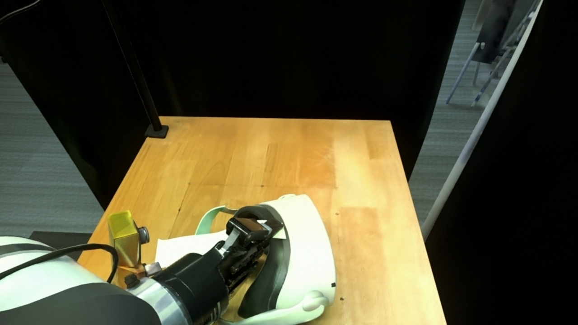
Prompt: Estimate depth: point (152, 67). Use a full sentence.
Response: Seen from the camera, point (152, 67) lies at a depth of 796mm.

Prompt: I want to know how far point (353, 194) is from the camera. Use a full sentence.
Response: The image puts point (353, 194) at a depth of 642mm.

Prompt: Looking at this photo, is point (196, 10) farther from the camera than point (100, 168)? Yes or no?
Response: No.

Prompt: depth check: point (97, 143) vs point (169, 301), which is farther
Use a full sentence.
Response: Ranking point (97, 143) and point (169, 301) by depth, the farther comes out as point (97, 143).

Prompt: What's the distance from my viewpoint to point (235, 234)? Use a full sentence.
Response: The depth of point (235, 234) is 352mm.

Prompt: need distance point (100, 168) to point (235, 234)
Use a full sentence.
Response: Point (100, 168) and point (235, 234) sit about 854mm from each other.

